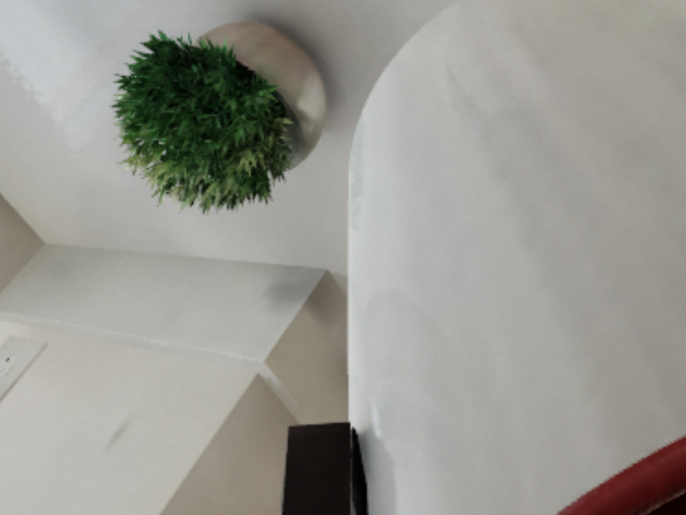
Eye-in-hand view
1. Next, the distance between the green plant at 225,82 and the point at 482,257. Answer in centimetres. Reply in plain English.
About 50.4cm, straight-line.
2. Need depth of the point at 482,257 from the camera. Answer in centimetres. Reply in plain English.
Maybe 9.2cm.
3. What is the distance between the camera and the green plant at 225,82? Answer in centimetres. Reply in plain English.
The depth is 57.9cm.
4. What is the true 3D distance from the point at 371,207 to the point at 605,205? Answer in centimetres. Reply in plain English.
That's roughly 4.9cm.
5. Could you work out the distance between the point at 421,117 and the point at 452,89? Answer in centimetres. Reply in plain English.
approx 0.5cm
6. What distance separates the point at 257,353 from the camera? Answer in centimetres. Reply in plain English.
Close to 81.2cm.
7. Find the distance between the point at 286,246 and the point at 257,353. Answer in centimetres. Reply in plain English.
approx 10.1cm
